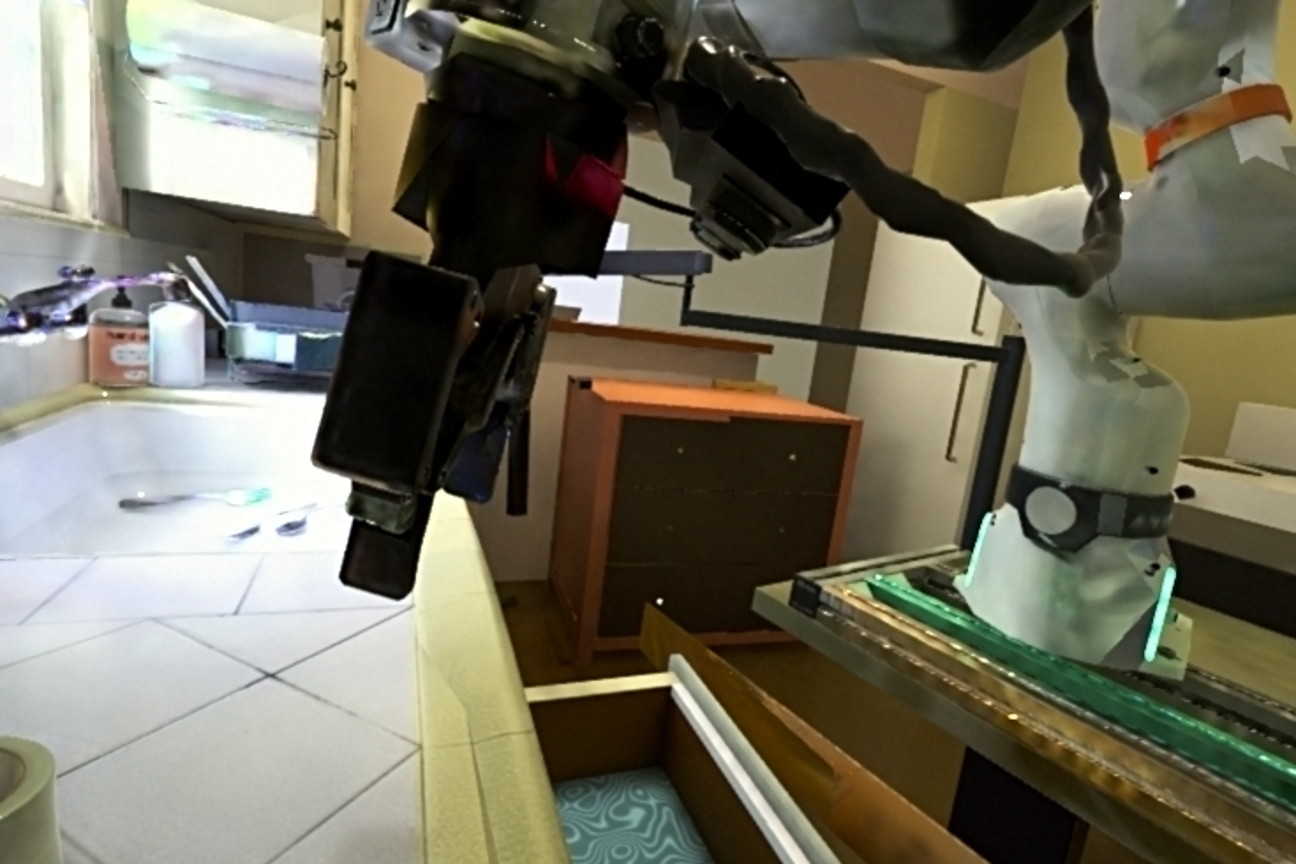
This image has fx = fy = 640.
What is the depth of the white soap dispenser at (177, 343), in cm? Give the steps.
Actual span ≈ 14.3 cm
Endpoints: (177, 303), (177, 385)
Span in pixels = 385 - 303 = 82 px
Depth = focal length * actual span / span in pixels = 640 * 14.3 / 82 = 111.6 cm
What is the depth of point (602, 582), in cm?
200.1
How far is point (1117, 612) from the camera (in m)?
0.509
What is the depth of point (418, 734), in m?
0.319
